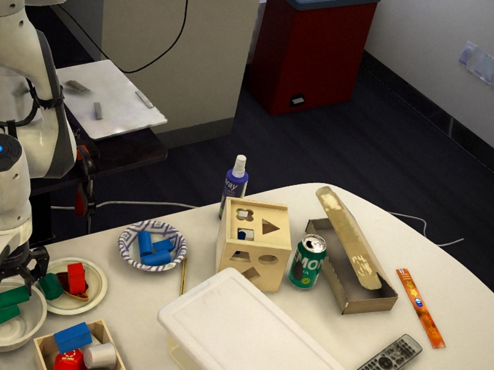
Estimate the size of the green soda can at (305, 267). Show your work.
Actual span ~ 12.6 cm
Edges: (298, 287), (317, 235)
Span in pixels = sqrt((317 - 298)**2 + (287 - 235)**2) = 55 px
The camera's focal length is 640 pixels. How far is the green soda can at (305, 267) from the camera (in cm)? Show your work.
Depth = focal length * actual span / span in pixels = 640 * 12.6 / 55 = 146.6 cm
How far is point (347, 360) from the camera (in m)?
1.318
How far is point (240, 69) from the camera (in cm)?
287.2
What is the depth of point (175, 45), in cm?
258.8
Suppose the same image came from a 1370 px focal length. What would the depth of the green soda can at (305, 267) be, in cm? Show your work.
Depth = focal length * actual span / span in pixels = 1370 * 12.6 / 55 = 313.9 cm
